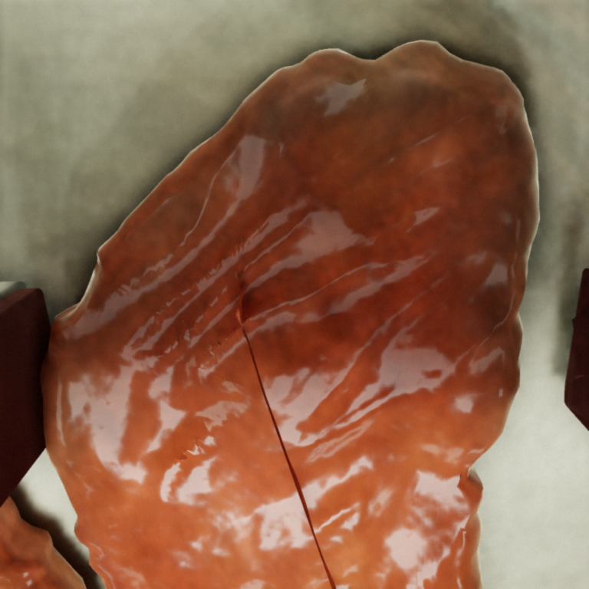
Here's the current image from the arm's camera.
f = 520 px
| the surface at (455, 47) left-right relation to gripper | right |
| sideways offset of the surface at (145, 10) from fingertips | left 2.2 cm |
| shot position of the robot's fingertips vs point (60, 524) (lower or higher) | higher |
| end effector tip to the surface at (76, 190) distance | 4.2 cm |
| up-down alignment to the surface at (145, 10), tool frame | up 4.5 cm |
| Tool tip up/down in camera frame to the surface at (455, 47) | up |
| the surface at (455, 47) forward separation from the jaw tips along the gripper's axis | 0.8 cm |
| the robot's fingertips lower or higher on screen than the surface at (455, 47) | lower |
